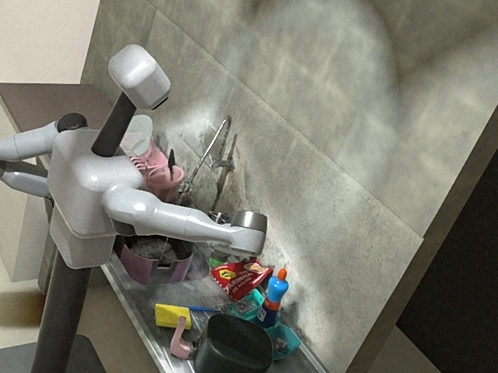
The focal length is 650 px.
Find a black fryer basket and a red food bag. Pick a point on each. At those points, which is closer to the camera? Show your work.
Black fryer basket: at (223, 366), depth ≈ 193.5 cm
Red food bag: at (242, 276), depth ≈ 237.3 cm
Comparison: 193.5 < 237.3
Closer to the camera: black fryer basket
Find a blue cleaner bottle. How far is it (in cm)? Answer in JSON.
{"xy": [274, 302], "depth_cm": 216.2}
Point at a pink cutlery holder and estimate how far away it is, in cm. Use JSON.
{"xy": [161, 187], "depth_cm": 270.1}
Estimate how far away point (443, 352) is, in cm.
354.9
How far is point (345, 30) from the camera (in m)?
2.05
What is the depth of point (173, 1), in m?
2.93
